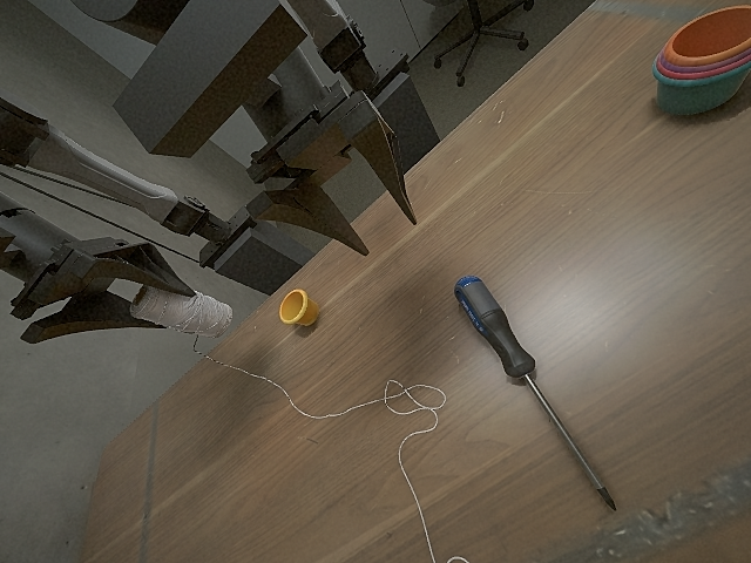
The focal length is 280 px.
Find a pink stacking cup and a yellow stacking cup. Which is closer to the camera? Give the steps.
Pink stacking cup: pixel (739, 63), depth ≈ 23.4 cm
Yellow stacking cup: pixel (309, 310), depth ≈ 43.4 cm
Compare the depths: 23.4 < 43.4
Closer to the camera: pink stacking cup
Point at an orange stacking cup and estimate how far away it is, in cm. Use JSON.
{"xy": [722, 31], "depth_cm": 25.7}
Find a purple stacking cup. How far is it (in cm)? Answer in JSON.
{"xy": [672, 68], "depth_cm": 25.8}
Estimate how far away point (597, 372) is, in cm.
24.4
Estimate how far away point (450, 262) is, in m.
0.36
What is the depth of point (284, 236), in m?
0.87
